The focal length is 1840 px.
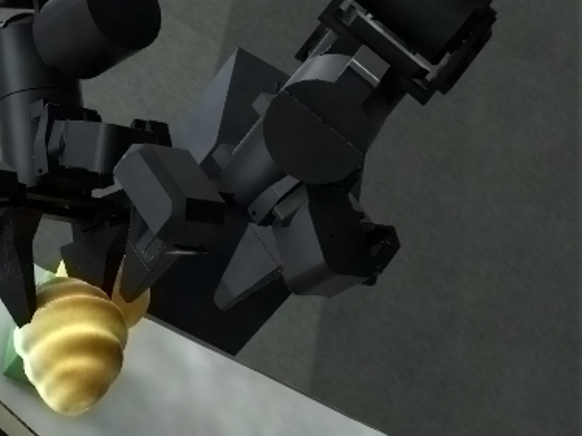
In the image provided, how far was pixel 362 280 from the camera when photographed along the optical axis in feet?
3.479

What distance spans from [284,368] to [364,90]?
68.36 inches

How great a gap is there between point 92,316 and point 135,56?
72.46 inches

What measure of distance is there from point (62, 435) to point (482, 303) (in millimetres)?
1770

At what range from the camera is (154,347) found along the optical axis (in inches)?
56.57

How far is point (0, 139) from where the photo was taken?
46.80 inches

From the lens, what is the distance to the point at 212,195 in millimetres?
1037

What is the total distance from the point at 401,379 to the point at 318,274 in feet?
5.839

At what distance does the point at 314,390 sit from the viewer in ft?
8.773

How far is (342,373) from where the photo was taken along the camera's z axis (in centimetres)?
273.1

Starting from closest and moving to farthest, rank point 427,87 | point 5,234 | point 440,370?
point 427,87
point 5,234
point 440,370

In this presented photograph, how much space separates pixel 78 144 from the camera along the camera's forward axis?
3.750 ft

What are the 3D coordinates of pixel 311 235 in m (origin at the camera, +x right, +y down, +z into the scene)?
(0.012, 0.010, 1.038)

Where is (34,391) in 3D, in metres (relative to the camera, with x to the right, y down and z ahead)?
(-0.188, 0.128, 1.341)

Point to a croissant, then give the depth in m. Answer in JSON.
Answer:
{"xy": [59, 330], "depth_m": 1.131}

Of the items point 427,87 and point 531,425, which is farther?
point 531,425

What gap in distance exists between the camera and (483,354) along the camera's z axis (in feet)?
9.666
